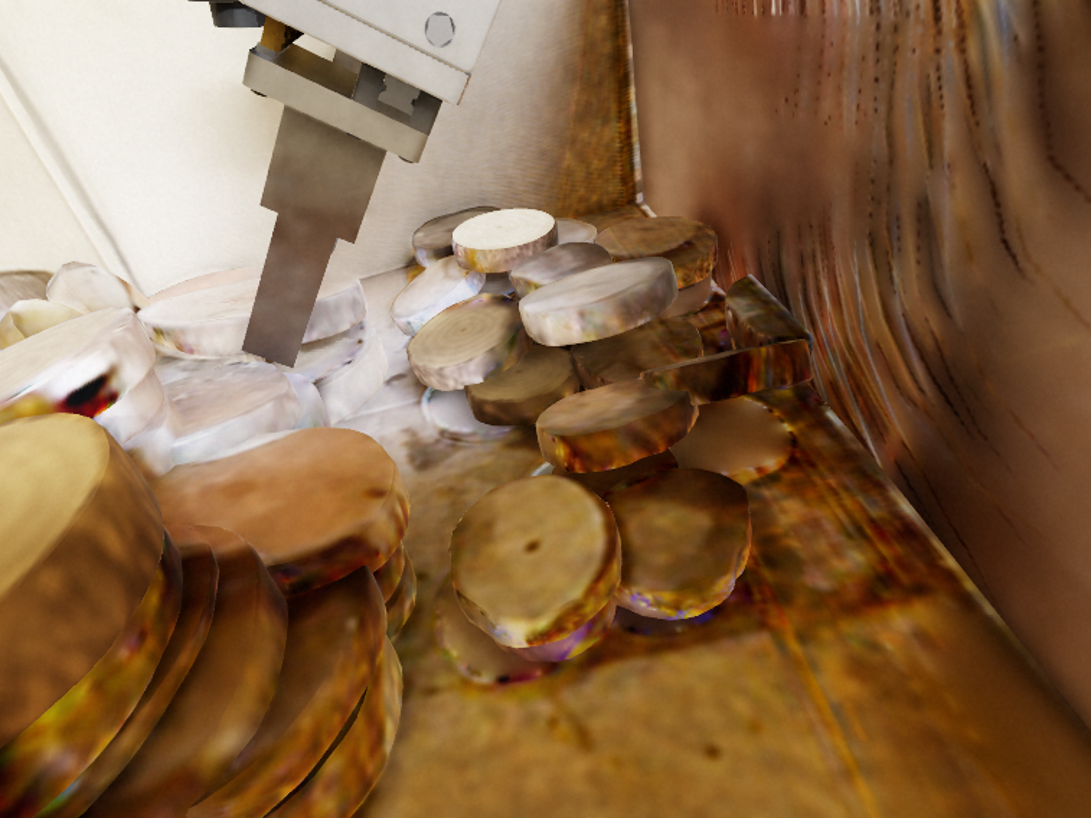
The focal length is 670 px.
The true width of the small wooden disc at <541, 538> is 3.3 centimetres.
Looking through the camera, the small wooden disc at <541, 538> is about 13.3 centimetres away.
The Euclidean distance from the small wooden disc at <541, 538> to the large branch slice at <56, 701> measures 8.4 centimetres.
